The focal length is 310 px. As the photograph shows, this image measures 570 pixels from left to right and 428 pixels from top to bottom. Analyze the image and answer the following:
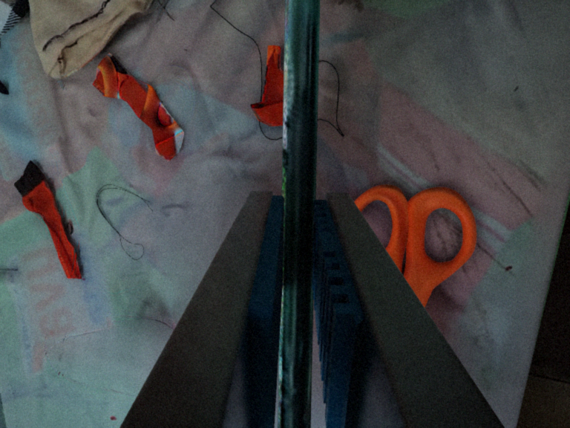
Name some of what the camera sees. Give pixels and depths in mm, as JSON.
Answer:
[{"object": "folded orange scrap", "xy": [139, 93], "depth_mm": 199}, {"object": "orange strip", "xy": [37, 183], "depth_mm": 219}, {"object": "orange scissors", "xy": [412, 218], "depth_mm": 160}]

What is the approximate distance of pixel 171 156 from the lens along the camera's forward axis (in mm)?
196

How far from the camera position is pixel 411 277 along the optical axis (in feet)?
0.529

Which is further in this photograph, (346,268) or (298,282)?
(298,282)

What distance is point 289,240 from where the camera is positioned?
0.250ft

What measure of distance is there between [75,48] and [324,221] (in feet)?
0.757

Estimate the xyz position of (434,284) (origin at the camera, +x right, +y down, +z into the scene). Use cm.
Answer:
(7.7, 3.7, 15.9)

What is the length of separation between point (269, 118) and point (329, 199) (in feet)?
0.383

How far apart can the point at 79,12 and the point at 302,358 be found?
9.54 inches

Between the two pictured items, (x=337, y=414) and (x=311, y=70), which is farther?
(x=311, y=70)

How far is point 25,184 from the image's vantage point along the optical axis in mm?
219

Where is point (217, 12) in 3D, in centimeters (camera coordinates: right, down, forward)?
(-4.1, -12.3, 18.7)

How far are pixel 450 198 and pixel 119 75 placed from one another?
0.706 ft

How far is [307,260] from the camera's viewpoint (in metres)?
0.076

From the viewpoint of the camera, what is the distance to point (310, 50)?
74 millimetres

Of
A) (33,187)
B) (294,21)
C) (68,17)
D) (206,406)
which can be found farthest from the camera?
(33,187)

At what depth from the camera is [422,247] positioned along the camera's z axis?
0.525ft

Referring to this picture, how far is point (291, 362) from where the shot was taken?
7.7 centimetres
